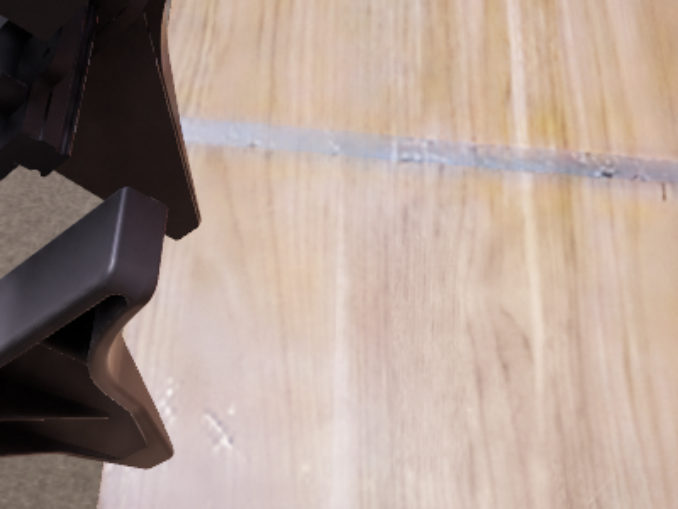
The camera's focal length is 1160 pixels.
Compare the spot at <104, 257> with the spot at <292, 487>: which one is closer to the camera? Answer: spot at <104, 257>
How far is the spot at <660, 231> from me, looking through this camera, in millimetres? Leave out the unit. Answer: 664
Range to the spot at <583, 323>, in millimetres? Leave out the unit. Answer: 622
